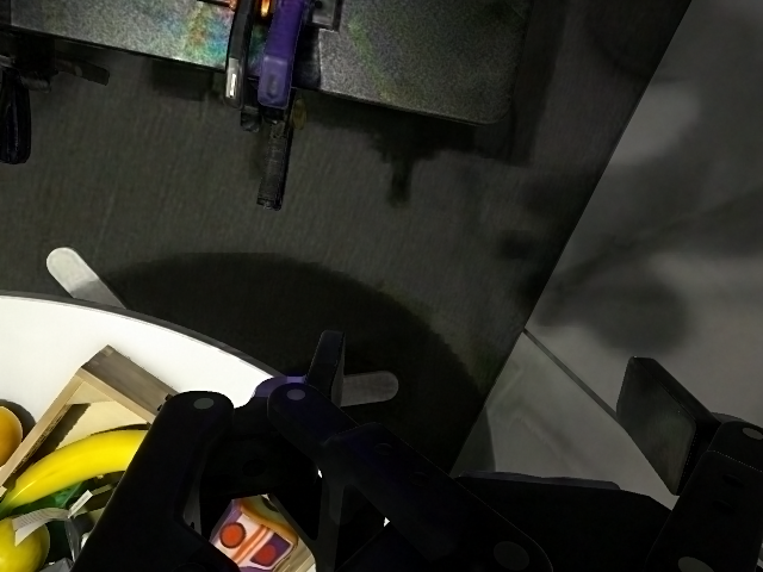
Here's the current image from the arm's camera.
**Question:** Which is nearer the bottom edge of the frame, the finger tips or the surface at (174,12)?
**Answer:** The finger tips

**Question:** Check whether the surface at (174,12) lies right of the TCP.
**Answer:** Nope

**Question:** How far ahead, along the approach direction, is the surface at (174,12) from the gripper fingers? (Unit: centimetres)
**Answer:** Approx. 26.0 cm

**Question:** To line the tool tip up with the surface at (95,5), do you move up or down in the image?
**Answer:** Up

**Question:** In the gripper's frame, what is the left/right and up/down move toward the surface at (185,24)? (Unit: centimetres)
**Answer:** Left 18.2 cm; up 13.6 cm

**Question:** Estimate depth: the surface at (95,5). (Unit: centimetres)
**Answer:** Approx. 36.9 cm

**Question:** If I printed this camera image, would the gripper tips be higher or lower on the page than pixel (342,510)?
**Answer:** Higher

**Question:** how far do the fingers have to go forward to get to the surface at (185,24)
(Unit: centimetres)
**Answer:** Approx. 26.0 cm

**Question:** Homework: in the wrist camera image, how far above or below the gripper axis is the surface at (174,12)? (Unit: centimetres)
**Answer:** Up 14.3 cm

